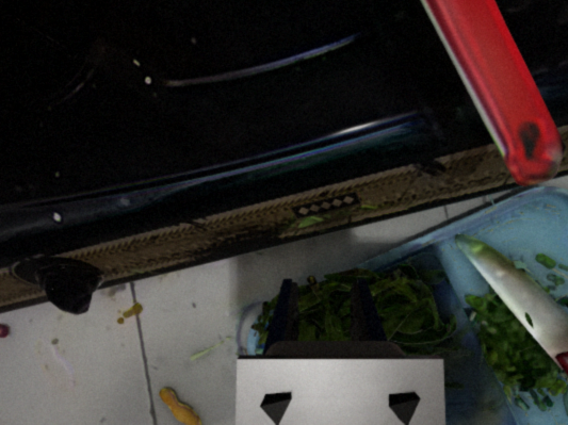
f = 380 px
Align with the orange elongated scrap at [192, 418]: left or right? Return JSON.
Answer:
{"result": "left"}
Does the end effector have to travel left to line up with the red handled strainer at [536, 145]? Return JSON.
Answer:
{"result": false}
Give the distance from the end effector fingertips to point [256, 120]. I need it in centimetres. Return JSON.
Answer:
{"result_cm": 12.3}
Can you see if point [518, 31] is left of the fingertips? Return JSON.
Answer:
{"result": false}
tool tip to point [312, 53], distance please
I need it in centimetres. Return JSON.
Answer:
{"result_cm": 14.9}
